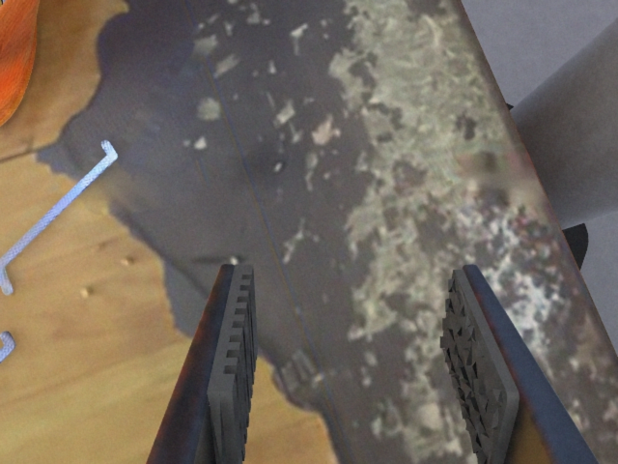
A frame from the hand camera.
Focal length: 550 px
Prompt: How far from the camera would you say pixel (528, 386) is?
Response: The depth is 0.089 m.

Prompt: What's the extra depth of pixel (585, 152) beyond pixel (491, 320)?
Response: It's 0.427 m farther away.

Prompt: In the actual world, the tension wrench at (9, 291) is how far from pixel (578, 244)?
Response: My estimate is 1.115 m.

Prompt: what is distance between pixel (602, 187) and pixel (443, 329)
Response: Best guess: 0.506 m.

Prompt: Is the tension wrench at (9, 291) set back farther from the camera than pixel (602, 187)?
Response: No.

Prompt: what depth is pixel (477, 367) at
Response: 0.104 m from the camera.

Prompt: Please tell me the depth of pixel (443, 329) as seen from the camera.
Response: 0.126 m.

